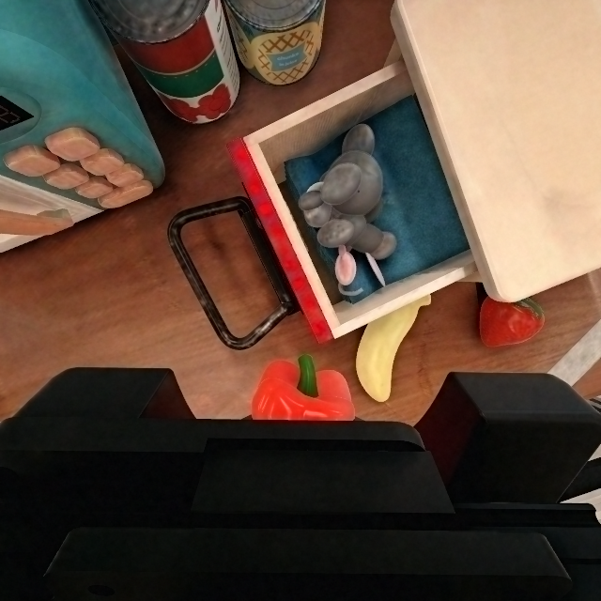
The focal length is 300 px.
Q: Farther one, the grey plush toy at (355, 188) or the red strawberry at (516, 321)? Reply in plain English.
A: The red strawberry, it's more distant.
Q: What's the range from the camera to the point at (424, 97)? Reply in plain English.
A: Depth: 14.0 cm.
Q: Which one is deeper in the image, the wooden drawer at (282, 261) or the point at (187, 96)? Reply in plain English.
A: That would be the point at (187, 96).
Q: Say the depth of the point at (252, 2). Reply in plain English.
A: Close to 18.0 cm.
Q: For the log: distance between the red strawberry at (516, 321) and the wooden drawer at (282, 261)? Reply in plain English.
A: They're about 17.5 cm apart.
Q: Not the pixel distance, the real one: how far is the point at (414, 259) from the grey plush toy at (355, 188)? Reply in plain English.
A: Around 6.6 cm, point to point.
